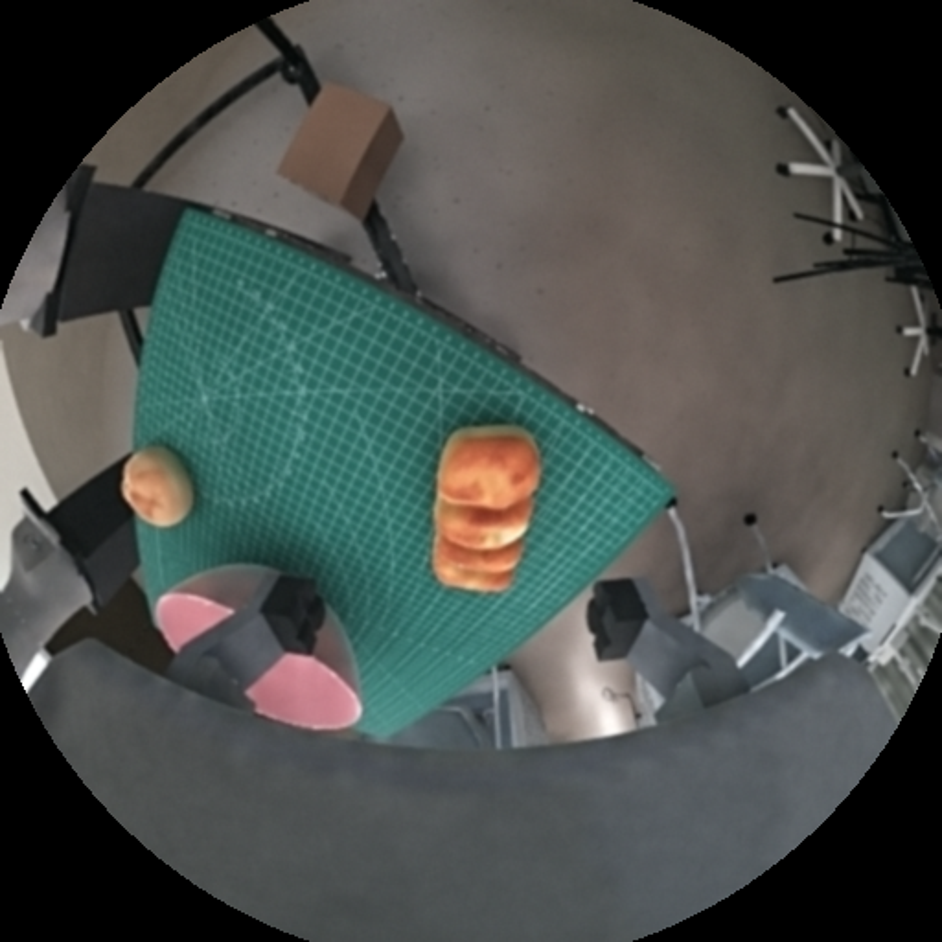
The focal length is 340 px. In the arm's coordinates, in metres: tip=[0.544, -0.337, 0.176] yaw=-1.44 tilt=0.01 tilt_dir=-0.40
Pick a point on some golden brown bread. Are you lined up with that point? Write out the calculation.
Golden brown bread: pixel (501, 471)
Going straight down, the gripper lands at: (460, 449)
Offset right in the image ≈ 0.022 m
Offset up in the image ≈ -0.011 m
Image right, in the arm's axes = (cos(yaw), sin(yaw)) = (cos(-1.44), sin(-1.44)) = (0.130, -0.991)
Image up, in the arm's axes = (-sin(yaw), cos(yaw)) = (0.991, 0.130)
Move = offset right × image right + offset up × image up = 0.022 × (0.130, -0.991) + (-0.011) × (0.991, 0.130) = (-0.008, -0.023) m
Target = tip + move = (0.544, -0.337) + (-0.008, -0.023) = (0.536, -0.360) m
Distance to move = √((-0.008)² + (-0.023)²) = 0.024 m
Lined up (within 0.02 m)? 0.024 ≥ 0.02, so no
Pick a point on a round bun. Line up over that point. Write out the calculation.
Round bun: pixel (148, 490)
Going straight down, the gripper lands at: (460, 449)
Offset right in the image ≈ -0.262 m
Offset up in the image ≈ -0.028 m
Image right, in the arm's axes = (cos(yaw), sin(yaw)) = (cos(-1.44), sin(-1.44)) = (0.130, -0.991)
Image up, in the arm's axes = (-sin(yaw), cos(yaw)) = (0.991, 0.130)
Move = offset right × image right + offset up × image up = -0.262 × (0.130, -0.991) + (-0.028) × (0.991, 0.130) = (-0.062, 0.256) m
Target = tip + move = (0.544, -0.337) + (-0.062, 0.256) = (0.482, -0.081) m
Distance to move = √((-0.062)² + 0.256²) = 0.263 m
Lined up before the move (within 0.02 m)? 0.263 ≥ 0.02, so no
